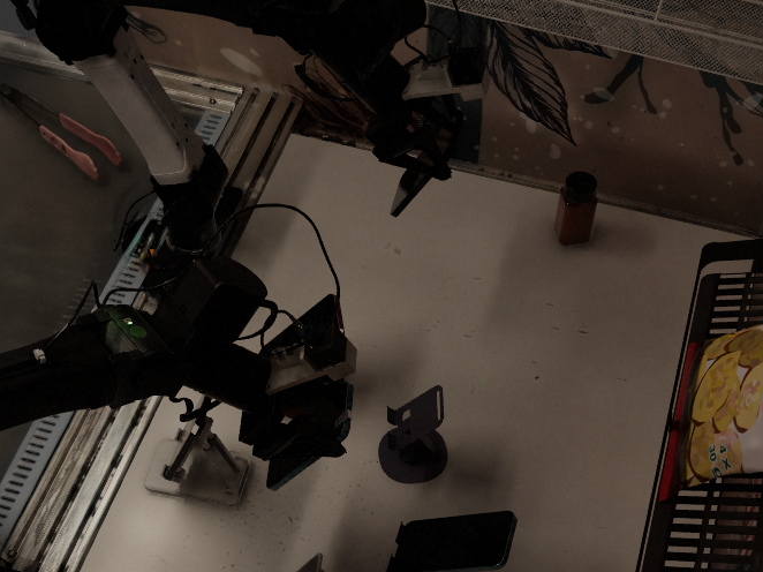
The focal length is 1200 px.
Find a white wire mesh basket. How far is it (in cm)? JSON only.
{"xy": [705, 34], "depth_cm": 137.4}
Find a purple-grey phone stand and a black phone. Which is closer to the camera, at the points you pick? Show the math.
Purple-grey phone stand: at (413, 453), depth ≈ 146.5 cm
Black phone: at (466, 543), depth ≈ 129.4 cm
Compare the depths: 129.4 < 146.5
Closer to the camera: black phone
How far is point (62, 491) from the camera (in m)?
1.417
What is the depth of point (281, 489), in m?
1.436
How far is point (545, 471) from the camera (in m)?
1.474
